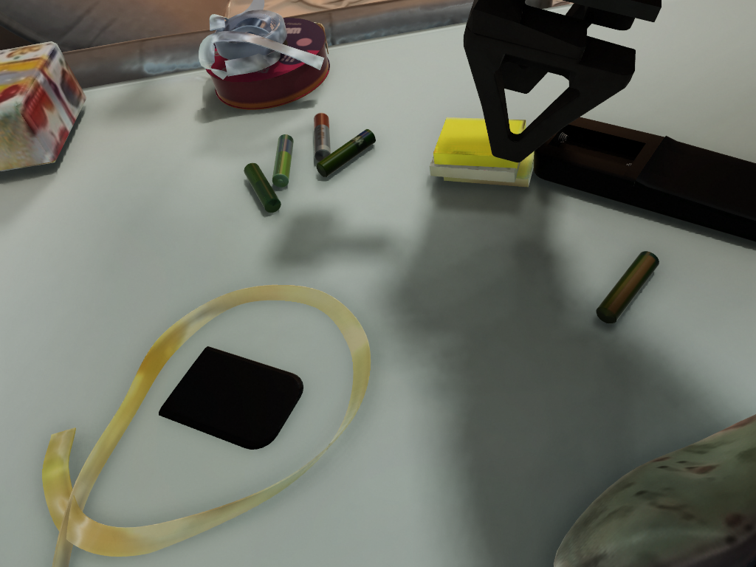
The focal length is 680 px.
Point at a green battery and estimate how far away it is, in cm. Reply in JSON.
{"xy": [358, 144], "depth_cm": 43.0}
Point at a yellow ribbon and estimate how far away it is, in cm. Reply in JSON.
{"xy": [63, 497], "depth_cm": 28.9}
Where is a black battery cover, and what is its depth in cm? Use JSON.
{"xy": [201, 397], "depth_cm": 32.2}
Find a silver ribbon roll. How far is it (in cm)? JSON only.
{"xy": [244, 46], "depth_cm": 46.5}
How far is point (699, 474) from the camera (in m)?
0.22
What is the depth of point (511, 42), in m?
0.26
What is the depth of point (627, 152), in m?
0.38
